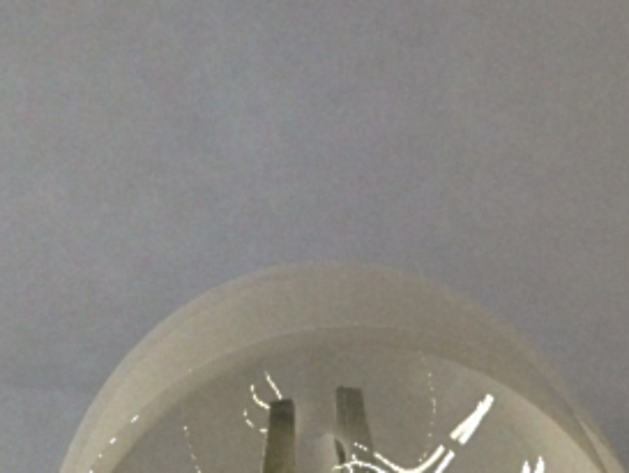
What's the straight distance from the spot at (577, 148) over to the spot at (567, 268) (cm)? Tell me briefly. About 10.6cm, straight-line.
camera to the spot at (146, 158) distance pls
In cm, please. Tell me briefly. Maybe 53.5cm.
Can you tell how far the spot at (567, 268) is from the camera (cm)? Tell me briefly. I'd estimate 57.6cm.
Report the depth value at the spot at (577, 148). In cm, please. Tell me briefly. I'd estimate 49.0cm.
